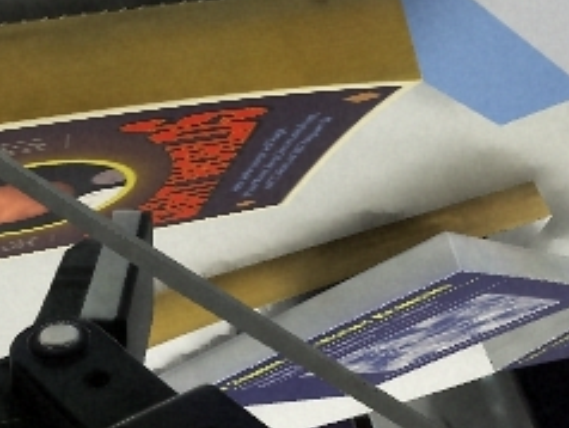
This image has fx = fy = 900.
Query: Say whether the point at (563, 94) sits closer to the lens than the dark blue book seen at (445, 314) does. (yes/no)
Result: yes
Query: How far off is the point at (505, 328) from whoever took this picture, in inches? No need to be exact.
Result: 24
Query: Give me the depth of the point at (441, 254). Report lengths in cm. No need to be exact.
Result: 42
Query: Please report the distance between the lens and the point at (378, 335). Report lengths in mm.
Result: 501
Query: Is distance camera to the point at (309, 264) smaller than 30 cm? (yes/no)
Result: no
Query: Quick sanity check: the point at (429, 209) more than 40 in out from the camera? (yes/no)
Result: no
